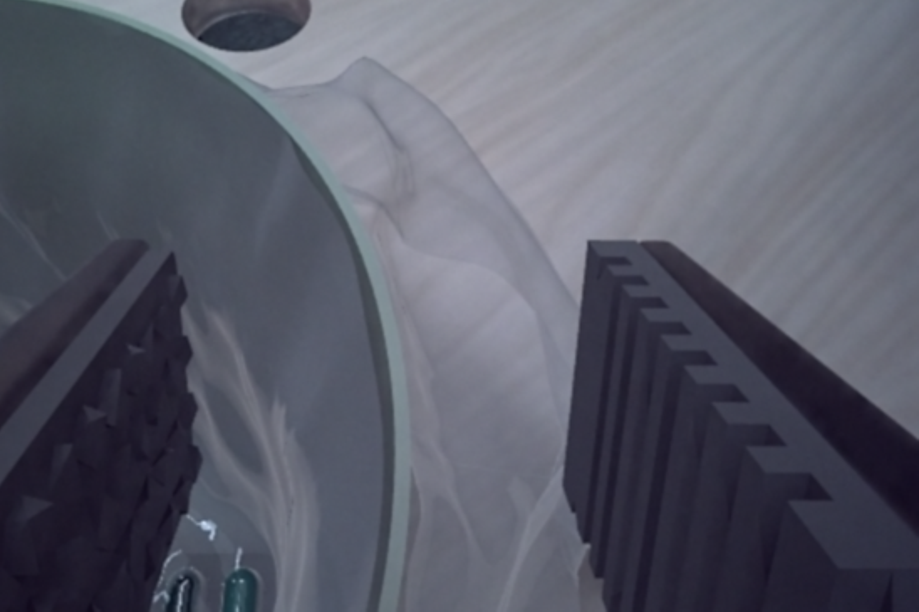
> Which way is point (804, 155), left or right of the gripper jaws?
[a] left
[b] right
b
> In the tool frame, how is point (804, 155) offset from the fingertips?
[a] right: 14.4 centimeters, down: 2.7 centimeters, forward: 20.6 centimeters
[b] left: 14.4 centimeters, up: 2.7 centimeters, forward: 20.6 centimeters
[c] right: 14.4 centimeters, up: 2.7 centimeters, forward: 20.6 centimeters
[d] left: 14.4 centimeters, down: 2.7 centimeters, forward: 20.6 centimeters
a
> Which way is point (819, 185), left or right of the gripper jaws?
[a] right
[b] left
a
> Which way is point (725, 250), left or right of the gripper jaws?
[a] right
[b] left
a
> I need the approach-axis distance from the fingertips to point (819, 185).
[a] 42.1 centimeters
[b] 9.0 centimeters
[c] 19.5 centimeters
c
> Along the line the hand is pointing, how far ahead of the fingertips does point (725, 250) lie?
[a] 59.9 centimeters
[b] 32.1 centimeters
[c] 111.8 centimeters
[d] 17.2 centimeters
d
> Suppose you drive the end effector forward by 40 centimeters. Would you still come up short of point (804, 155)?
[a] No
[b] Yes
a
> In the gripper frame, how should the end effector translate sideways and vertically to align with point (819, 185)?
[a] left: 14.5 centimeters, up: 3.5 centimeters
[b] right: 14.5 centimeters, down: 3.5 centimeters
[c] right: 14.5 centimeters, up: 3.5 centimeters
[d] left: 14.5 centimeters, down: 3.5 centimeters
b
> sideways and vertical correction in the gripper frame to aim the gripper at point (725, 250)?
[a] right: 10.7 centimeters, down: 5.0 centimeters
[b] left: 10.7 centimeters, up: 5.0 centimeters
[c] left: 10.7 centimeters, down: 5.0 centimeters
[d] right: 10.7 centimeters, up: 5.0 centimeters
a
